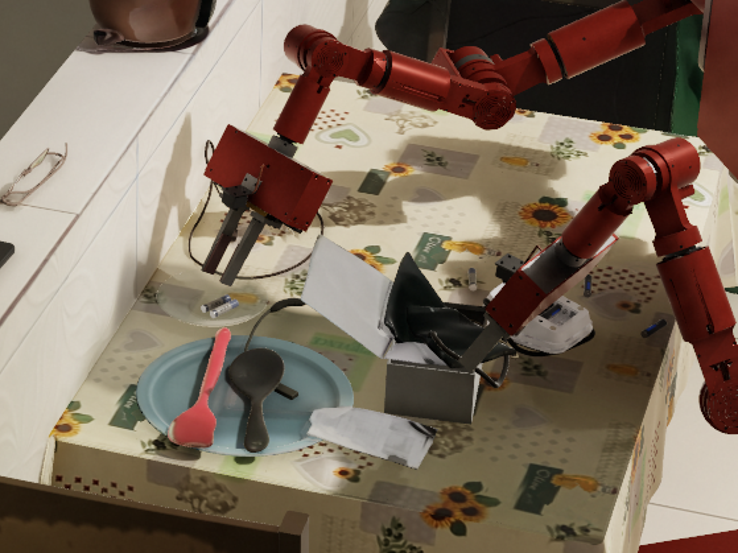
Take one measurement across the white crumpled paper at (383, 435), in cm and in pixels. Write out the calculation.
Physical size ~ 14.7 cm
Edges: (311, 413), (428, 449)
Size in the image = sqrt((428 - 311)**2 + (449 - 413)**2) = 122 px
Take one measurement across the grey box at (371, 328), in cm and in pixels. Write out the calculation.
Physical size ~ 26.4 cm
Edges: (310, 261), (457, 422)
Size in the image = sqrt((457 - 310)**2 + (422 - 261)**2) = 218 px
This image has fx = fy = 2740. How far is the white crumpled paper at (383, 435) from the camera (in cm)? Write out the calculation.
Distance from the camera = focal length * physical size / size in the image = 2740 * 14.7 / 122 = 330.1 cm
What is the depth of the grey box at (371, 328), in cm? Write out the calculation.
Distance from the camera = focal length * physical size / size in the image = 2740 * 26.4 / 218 = 331.8 cm
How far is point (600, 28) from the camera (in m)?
3.611
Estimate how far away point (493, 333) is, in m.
3.045
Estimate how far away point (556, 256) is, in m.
2.995
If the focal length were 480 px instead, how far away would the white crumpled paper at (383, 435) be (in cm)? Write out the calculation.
Distance from the camera = focal length * physical size / size in the image = 480 * 14.7 / 122 = 57.8 cm
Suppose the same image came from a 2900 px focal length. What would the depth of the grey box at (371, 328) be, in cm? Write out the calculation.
Distance from the camera = focal length * physical size / size in the image = 2900 * 26.4 / 218 = 351.2 cm
